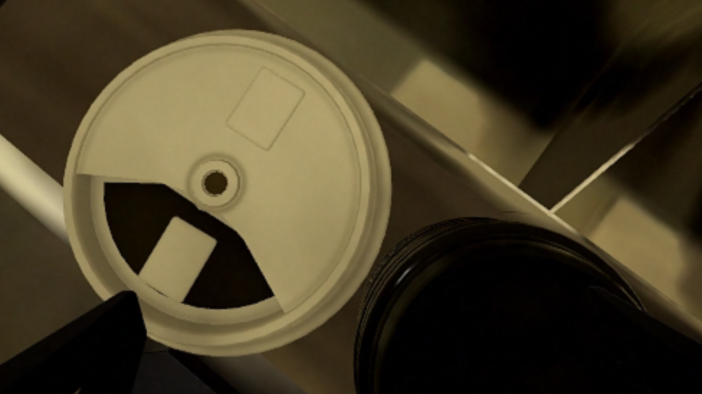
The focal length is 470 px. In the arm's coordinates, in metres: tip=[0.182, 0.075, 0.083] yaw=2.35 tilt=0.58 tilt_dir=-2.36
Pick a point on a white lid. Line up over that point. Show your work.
White lid: at (317, 140)
Going straight down, the gripper lands at: (356, 289)
Error right in the image ≈ -0.009 m
Error up in the image ≈ 0.040 m
Image right, in the arm's axes = (cos(yaw), sin(yaw)) = (cos(2.35), sin(2.35)) = (-0.703, 0.711)
Image up, in the arm's axes = (-sin(yaw), cos(yaw)) = (-0.711, -0.703)
Move = error right × image right + error up × image up = -0.009 × (-0.703, 0.711) + 0.040 × (-0.711, -0.703) = (-0.022, -0.035) m
New position = tip + move = (0.182, 0.075) + (-0.022, -0.035) = (0.160, 0.040) m
Distance to move = √((-0.022)² + (-0.035)²) = 0.041 m
Already lined up (within 0.02 m)? 0.041 ≥ 0.02, so no
